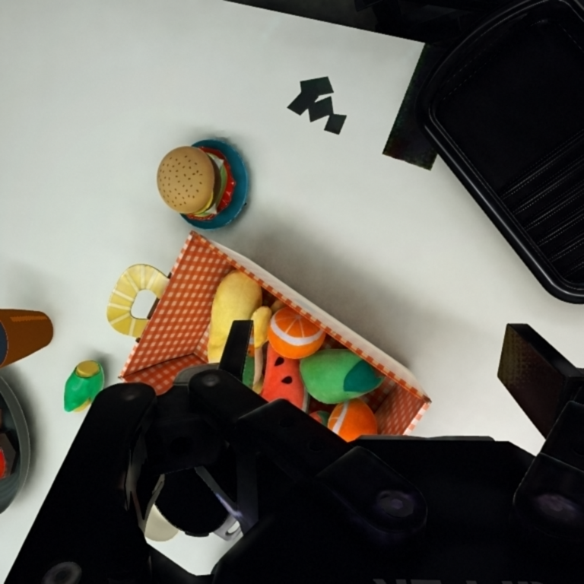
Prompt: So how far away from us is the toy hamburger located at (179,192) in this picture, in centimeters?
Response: 47 centimeters

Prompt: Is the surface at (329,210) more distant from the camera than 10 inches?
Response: yes

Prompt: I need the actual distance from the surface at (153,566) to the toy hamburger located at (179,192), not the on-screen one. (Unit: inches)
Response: 17 inches

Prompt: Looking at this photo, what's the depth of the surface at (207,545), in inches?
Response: 23 inches

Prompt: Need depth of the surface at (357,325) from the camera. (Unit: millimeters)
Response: 491 millimeters

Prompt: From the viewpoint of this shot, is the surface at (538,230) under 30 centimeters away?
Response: no

